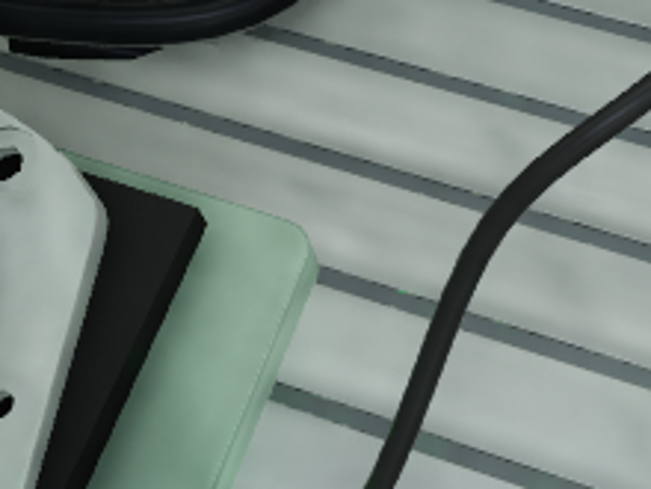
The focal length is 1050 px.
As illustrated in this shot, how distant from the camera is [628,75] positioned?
270mm

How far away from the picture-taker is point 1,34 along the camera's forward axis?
0.289 m

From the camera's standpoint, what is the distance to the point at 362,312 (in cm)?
25.8

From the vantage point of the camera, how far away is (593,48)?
0.899 feet

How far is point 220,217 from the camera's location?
0.256 metres

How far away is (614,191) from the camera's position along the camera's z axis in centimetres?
25.9

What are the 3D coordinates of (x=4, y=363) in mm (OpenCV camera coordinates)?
(-67, 24, 233)

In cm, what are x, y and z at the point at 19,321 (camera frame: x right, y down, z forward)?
(-6.5, 1.6, 23.6)

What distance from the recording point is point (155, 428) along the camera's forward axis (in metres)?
0.240

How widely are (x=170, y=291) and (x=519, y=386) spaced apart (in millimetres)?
84

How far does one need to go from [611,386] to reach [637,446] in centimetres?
1.5

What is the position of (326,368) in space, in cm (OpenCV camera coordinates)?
(0.1, 2.9, 25.4)

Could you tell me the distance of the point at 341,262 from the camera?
0.263 m

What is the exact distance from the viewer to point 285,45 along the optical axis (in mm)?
287

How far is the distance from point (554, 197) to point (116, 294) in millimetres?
108
